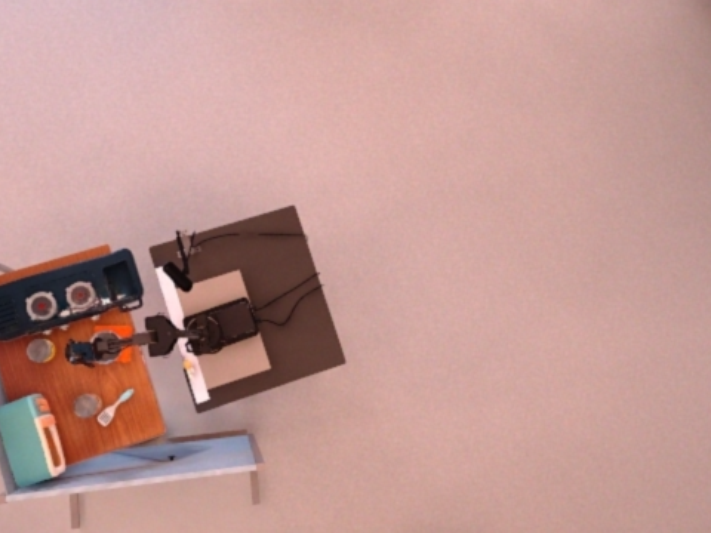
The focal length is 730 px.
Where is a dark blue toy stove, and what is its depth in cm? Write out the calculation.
Position in the image: (19, 316)
Edges: (52, 269), (68, 324)
Apparent size = sqrt((68 - 52)^2 + (324 - 269)^2) = 57 px
True size ≈ 16.7 cm
Depth = focal length * true size / apparent size = 730 * 16.7 / 57 = 213.9 cm
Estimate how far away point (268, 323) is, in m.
2.282
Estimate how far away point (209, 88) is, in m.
3.083
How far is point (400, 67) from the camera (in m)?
3.230
